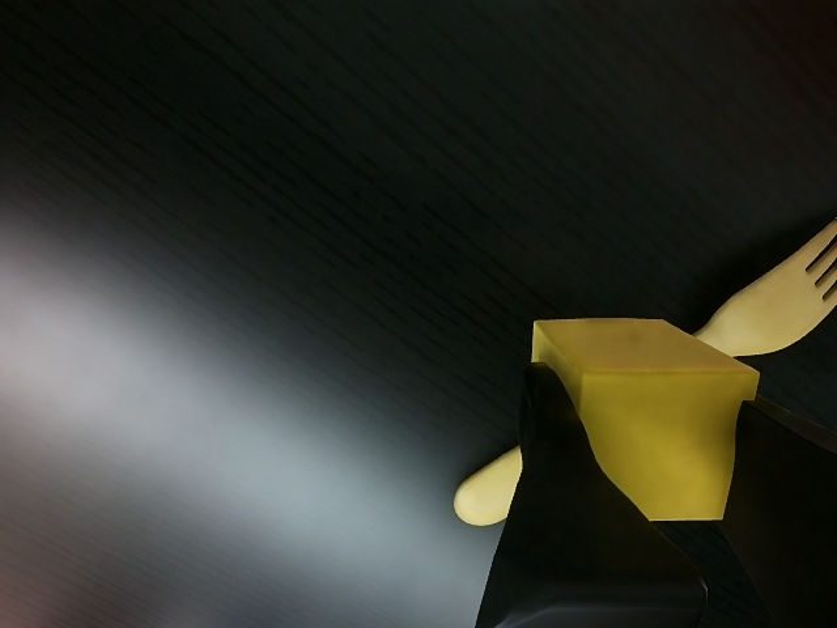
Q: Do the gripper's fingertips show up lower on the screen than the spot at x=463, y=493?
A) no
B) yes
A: A
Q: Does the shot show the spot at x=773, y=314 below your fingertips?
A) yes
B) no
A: B
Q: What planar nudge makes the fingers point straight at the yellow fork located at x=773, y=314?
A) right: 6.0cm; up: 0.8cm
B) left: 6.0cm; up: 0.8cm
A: A
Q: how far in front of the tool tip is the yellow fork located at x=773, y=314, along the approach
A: 3.0cm
